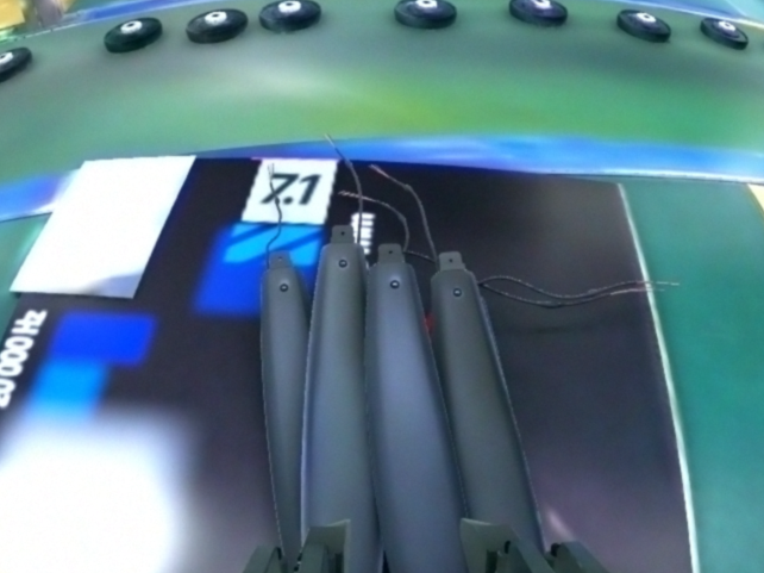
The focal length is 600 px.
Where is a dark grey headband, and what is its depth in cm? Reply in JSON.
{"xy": [414, 559], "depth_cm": 25.2}
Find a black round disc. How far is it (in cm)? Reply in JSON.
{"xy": [269, 16], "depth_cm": 61.9}
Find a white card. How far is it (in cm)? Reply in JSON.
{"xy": [86, 220], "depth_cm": 43.0}
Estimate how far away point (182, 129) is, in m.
0.507
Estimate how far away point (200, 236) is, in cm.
41.8
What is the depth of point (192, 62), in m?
0.582
